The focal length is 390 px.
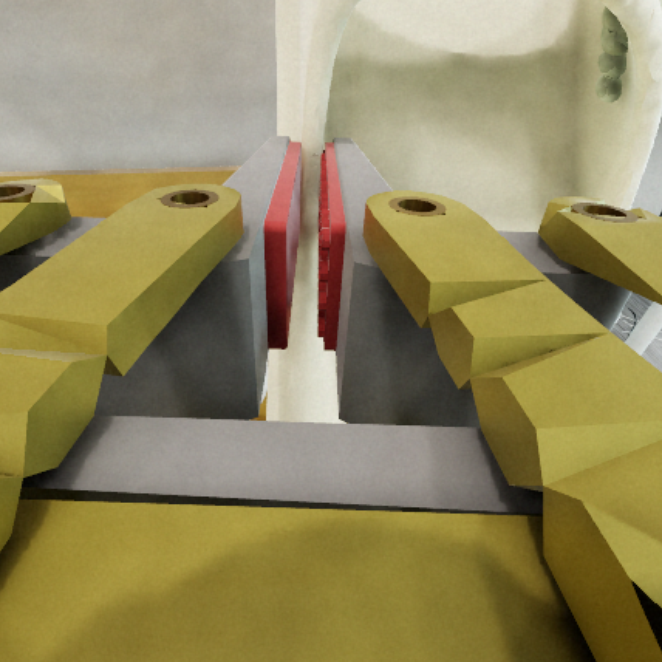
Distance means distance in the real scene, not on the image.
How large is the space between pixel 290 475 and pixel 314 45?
0.085 m

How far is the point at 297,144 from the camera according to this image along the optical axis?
0.090 m

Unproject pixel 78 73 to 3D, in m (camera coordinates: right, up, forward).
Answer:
(-0.267, 0.271, 0.376)

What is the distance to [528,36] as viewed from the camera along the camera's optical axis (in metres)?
0.119

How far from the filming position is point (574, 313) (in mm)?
26

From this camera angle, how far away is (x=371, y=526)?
0.019m

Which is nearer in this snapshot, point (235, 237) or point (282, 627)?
point (282, 627)

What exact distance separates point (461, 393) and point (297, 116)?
0.300ft

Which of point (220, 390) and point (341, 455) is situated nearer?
point (341, 455)

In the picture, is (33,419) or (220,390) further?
(220,390)

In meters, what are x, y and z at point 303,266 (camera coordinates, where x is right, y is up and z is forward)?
(-0.008, 0.018, 0.103)

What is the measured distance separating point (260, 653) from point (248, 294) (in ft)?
0.104

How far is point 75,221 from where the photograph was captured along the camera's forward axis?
44 mm

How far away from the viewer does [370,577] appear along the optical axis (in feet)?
0.056

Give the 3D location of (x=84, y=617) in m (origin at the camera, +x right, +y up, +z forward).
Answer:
(-0.009, -0.011, 0.015)

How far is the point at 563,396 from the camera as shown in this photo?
0.020 meters

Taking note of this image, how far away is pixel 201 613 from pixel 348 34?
5.55 inches

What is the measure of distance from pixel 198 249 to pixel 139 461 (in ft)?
0.058

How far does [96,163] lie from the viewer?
439 millimetres

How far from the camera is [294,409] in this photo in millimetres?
105
